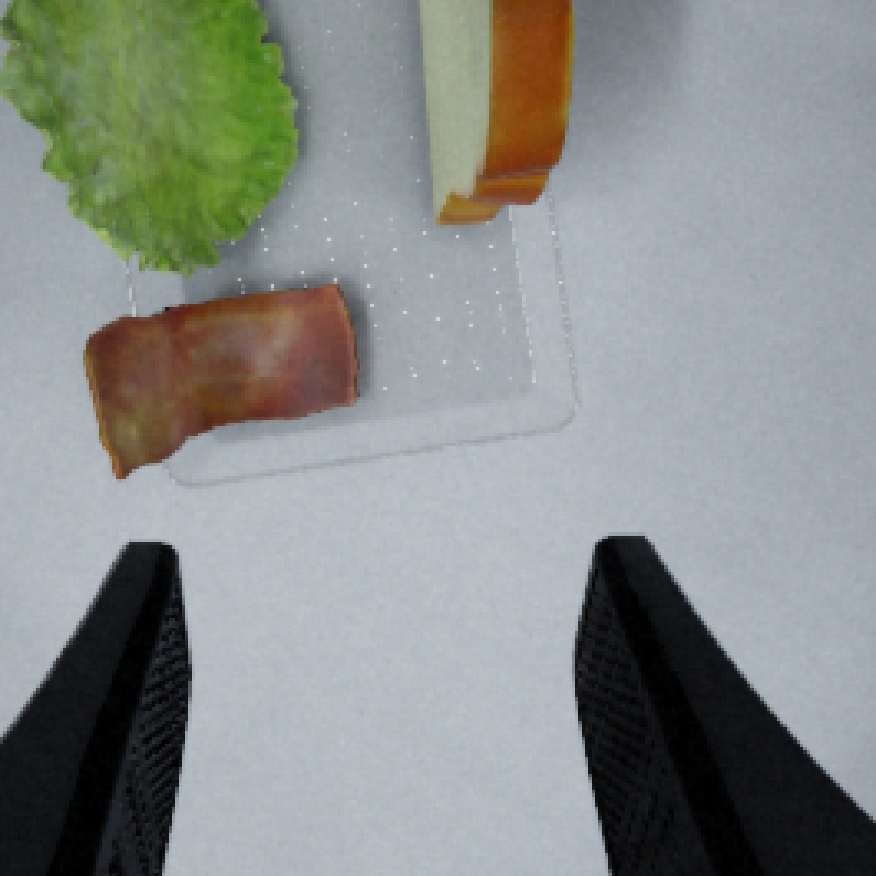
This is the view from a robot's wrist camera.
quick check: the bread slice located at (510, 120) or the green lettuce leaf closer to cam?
the bread slice
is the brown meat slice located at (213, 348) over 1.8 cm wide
yes
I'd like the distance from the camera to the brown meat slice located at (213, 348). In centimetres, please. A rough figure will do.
39 cm
